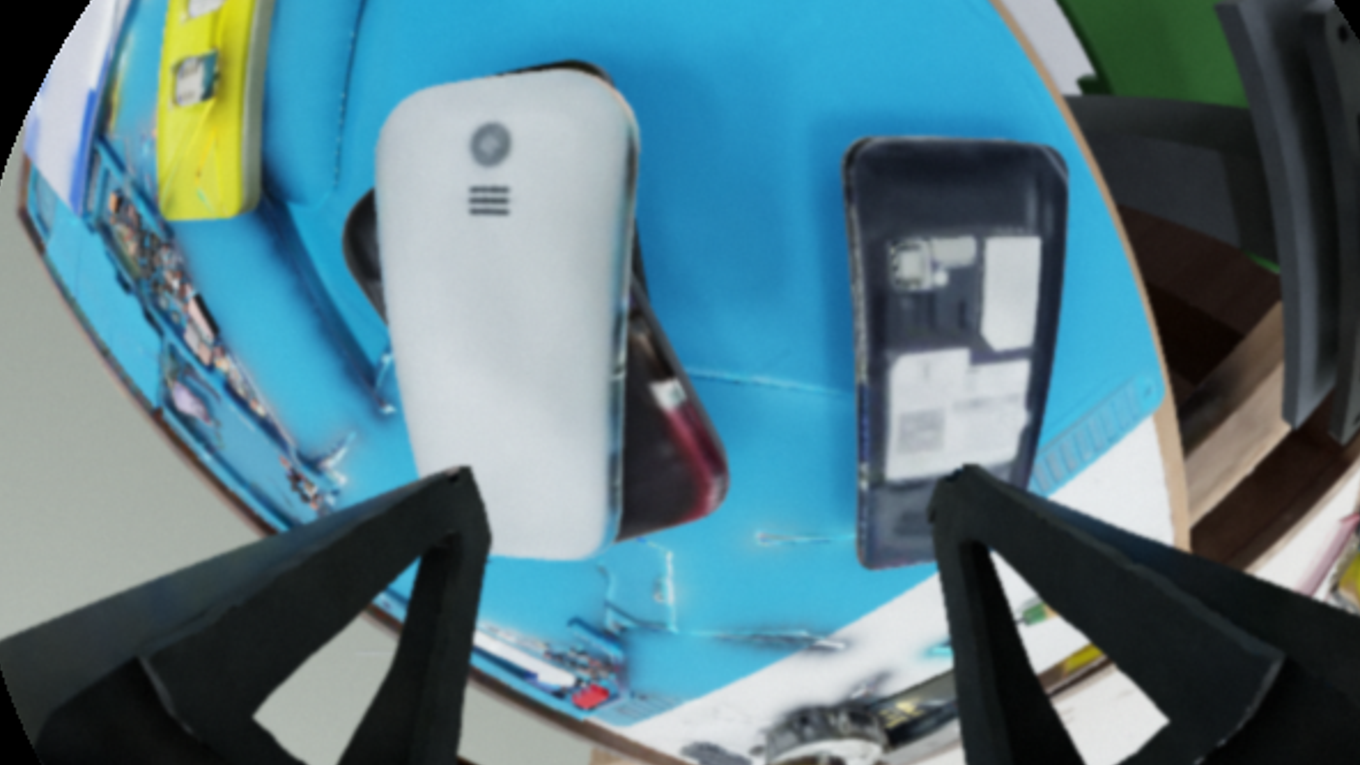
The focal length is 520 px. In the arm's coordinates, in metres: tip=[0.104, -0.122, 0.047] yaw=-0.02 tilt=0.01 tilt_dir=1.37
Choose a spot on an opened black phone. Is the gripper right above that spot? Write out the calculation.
Opened black phone: pixel (929, 265)
Where the gripper would land: (710, 339)
Error right in the picture: about 0.052 m
Error up in the picture: about 0.029 m
Picture right, in the arm's axes = (cos(yaw), sin(yaw)) = (cos(-0.02), sin(-0.02)) = (1.000, -0.020)
Picture up, in the arm's axes = (-sin(yaw), cos(yaw)) = (0.020, 1.000)
Move = error right * picture right + error up * picture up = 0.052 * (1.000, -0.020) + 0.029 * (0.020, 1.000) = (0.053, 0.028) m
Goal = tip + move = (0.104, -0.122) + (0.053, 0.028) = (0.157, -0.094) m
Length of the move = sqrt(0.053^2 + 0.028^2) = 0.060 m
Lined up (within 0.02 m)? 0.060 >= 0.02, so no
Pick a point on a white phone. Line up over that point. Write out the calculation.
White phone: pixel (478, 308)
Where the gripper would land: (710, 339)
Error right in the picture: about -0.047 m
Error up in the picture: about 0.025 m
Picture right, in the arm's axes = (cos(yaw), sin(yaw)) = (cos(-0.02), sin(-0.02)) = (1.000, -0.020)
Picture up, in the arm's axes = (-sin(yaw), cos(yaw)) = (0.020, 1.000)
Move = error right * picture right + error up * picture up = -0.047 * (1.000, -0.020) + 0.025 * (0.020, 1.000) = (-0.046, 0.026) m
Goal = tip + move = (0.104, -0.122) + (-0.046, 0.026) = (0.058, -0.096) m
Length of the move = sqrt((-0.046)^2 + 0.026^2) = 0.053 m
Lined up before moving (within 0.02 m)? 0.053 >= 0.02, so no
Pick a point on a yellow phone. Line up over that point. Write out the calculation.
Yellow phone: pixel (203, 134)
Where the gripper would land: (710, 339)
Error right in the picture: about -0.164 m
Error up in the picture: about 0.088 m
Picture right, in the arm's axes = (cos(yaw), sin(yaw)) = (cos(-0.02), sin(-0.02)) = (1.000, -0.020)
Picture up, in the arm's axes = (-sin(yaw), cos(yaw)) = (0.020, 1.000)
Move = error right * picture right + error up * picture up = -0.164 * (1.000, -0.020) + 0.088 * (0.020, 1.000) = (-0.162, 0.091) m
Goal = tip + move = (0.104, -0.122) + (-0.162, 0.091) = (-0.058, -0.031) m
Length of the move = sqrt((-0.162)^2 + 0.091^2) = 0.186 m
Lined up before moving (within 0.02 m)? 0.186 >= 0.02, so no
